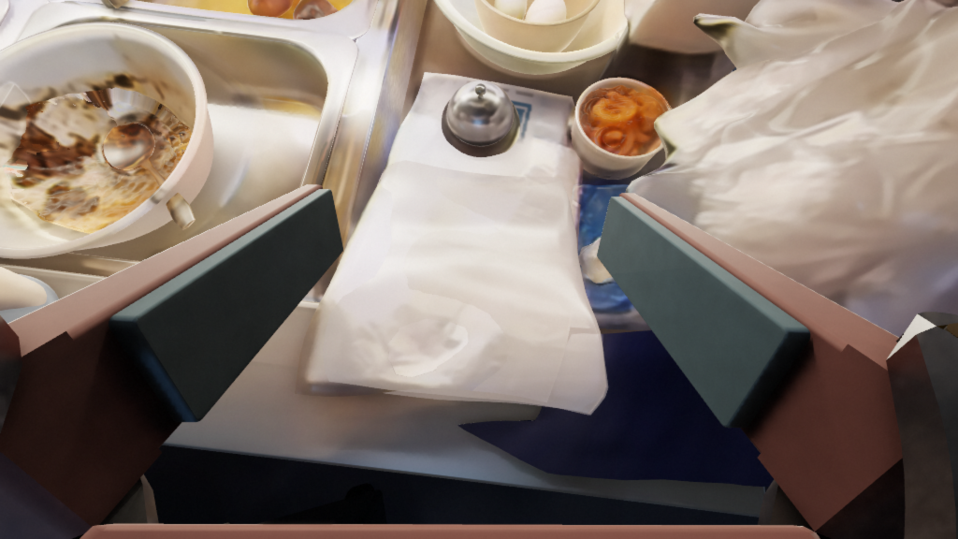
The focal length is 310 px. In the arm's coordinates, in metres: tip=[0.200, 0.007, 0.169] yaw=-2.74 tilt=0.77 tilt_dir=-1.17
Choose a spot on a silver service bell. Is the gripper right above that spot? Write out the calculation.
Silver service bell: at (481, 118)
Where the gripper would land: (470, 288)
Gap right in the image ≈ 0.007 m
Gap up in the image ≈ 0.175 m
Image right, in the arm's axes = (cos(yaw), sin(yaw)) = (cos(-2.74), sin(-2.74)) = (-0.920, -0.391)
Image up, in the arm's axes = (-sin(yaw), cos(yaw)) = (0.391, -0.920)
Move = gap right × image right + gap up × image up = 0.007 × (-0.920, -0.391) + 0.175 × (0.391, -0.920) = (0.062, -0.164) m
Goal = tip + move = (0.200, 0.007) + (0.062, -0.164) = (0.262, -0.157) m
Length of the move = √(0.062² + (-0.164)²) = 0.175 m
Lined up (within 0.02 m)? 0.175 ≥ 0.02, so no
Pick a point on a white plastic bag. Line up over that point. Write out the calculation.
White plastic bag: at (535, 290)
Where the gripper would land: (470, 288)
Gap right in the image ≈ 0.048 m
Gap up in the image ≈ -0.001 m
Image right, in the arm's axes = (cos(yaw), sin(yaw)) = (cos(-2.74), sin(-2.74)) = (-0.920, -0.391)
Image up, in the arm's axes = (-sin(yaw), cos(yaw)) = (0.391, -0.920)
Move = gap right × image right + gap up × image up = 0.048 × (-0.920, -0.391) + (-0.001) × (0.391, -0.920) = (-0.045, -0.018) m
Goal = tip + move = (0.200, 0.007) + (-0.045, -0.018) = (0.155, -0.011) m
Length of the move = √((-0.045)² + (-0.018)²) = 0.048 m
Lined up to begin with (within 0.02 m)? 0.048 ≥ 0.02, so no
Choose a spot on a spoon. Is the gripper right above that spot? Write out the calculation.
Spoon: at (140, 136)
Where the gripper would land: (470, 288)
Gap right in the image ≈ -0.348 m
Gap up in the image ≈ 0.167 m
Image right, in the arm's axes = (cos(yaw), sin(yaw)) = (cos(-2.74), sin(-2.74)) = (-0.920, -0.391)
Image up, in the arm's axes = (-sin(yaw), cos(yaw)) = (0.391, -0.920)
Move = gap right × image right + gap up × image up = -0.348 × (-0.920, -0.391) + 0.167 × (0.391, -0.920) = (0.385, -0.018) m
Goal = tip + move = (0.200, 0.007) + (0.385, -0.018) = (0.585, -0.011) m
Length of the move = √(0.385² + (-0.018)²) = 0.385 m
Lined up (within 0.02 m)? 0.385 ≥ 0.02, so no
